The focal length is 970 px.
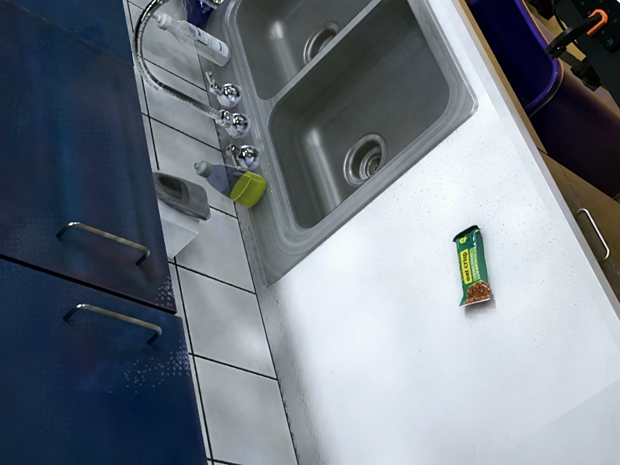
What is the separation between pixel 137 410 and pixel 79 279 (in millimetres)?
155

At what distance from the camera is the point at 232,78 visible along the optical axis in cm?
223.9

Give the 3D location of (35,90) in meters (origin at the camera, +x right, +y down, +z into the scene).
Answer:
(-0.327, -0.169, 1.161)

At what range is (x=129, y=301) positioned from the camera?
41.35 inches

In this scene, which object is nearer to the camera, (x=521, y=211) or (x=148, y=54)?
(x=521, y=211)

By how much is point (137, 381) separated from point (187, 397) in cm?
6.4

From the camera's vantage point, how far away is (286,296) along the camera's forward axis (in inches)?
73.38

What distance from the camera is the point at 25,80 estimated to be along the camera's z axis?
115.9cm

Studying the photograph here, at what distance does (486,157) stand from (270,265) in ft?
1.709

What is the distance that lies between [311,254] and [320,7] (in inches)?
29.15

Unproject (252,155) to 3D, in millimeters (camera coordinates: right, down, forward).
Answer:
(-121, -163, 2048)

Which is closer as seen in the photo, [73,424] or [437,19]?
[73,424]

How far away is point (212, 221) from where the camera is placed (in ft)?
6.483

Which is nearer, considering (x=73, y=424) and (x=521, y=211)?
(x=73, y=424)

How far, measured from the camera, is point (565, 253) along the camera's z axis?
56.61 inches

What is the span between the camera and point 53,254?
3.308 feet

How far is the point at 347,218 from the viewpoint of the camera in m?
1.804
